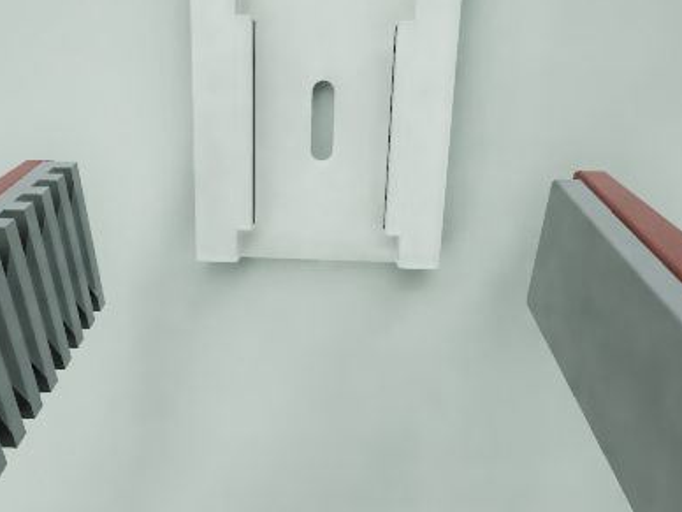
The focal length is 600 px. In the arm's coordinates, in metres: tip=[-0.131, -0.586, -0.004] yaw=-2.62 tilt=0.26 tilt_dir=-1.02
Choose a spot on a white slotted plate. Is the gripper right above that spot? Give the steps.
White slotted plate: pixel (334, 14)
Where the gripper would land: (320, 208)
Offset right in the picture ≈ 0.001 m
Offset up in the picture ≈ 0.030 m
Picture right, in the arm's axes = (cos(yaw), sin(yaw)) = (cos(-2.62), sin(-2.62)) = (-0.867, -0.498)
Picture up, in the arm's axes = (-sin(yaw), cos(yaw)) = (0.498, -0.867)
Move = offset right × picture right + offset up × picture up = 0.001 × (-0.867, -0.498) + 0.030 × (0.498, -0.867) = (0.014, -0.027) m
Goal = tip + move = (-0.131, -0.586) + (0.014, -0.027) = (-0.117, -0.613) m
Length of the move = √(0.014² + (-0.027)²) = 0.030 m
Lined up (within 0.02 m)? 0.030 ≥ 0.02, so no
